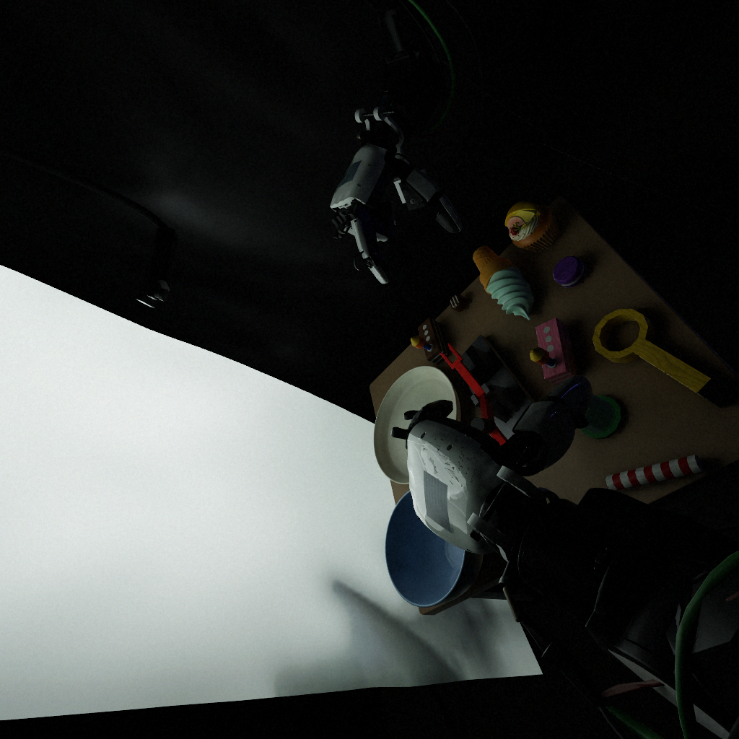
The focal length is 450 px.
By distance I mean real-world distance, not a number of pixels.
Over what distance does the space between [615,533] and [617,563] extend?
19mm

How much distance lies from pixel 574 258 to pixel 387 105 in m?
0.318

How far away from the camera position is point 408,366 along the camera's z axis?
33.07 inches

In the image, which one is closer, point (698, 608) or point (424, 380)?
point (698, 608)

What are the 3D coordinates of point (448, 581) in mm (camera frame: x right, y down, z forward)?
(105, 283, 599)

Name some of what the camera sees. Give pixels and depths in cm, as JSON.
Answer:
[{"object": "ice cream cone", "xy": [512, 297], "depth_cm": 63.8}, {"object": "macaron", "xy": [568, 267], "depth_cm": 59.6}, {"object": "candy stick", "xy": [693, 466], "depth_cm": 42.0}, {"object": "cupcake", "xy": [541, 226], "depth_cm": 63.3}]

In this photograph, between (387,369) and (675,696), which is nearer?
(675,696)

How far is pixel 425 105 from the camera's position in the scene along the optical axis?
59.6cm

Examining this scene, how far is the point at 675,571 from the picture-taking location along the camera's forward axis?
21.4 cm

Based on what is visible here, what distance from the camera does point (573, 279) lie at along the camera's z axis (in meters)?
0.590

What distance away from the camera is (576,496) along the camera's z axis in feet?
1.685

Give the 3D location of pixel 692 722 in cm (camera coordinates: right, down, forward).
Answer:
(12.3, 13.4, 17.1)

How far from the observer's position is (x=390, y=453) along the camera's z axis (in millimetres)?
790

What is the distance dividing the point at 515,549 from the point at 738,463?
0.284 meters

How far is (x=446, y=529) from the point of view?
336mm

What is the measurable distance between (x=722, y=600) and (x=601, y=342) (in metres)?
0.412

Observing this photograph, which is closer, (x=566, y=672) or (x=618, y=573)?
(x=618, y=573)

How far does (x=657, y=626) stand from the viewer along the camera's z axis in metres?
0.202
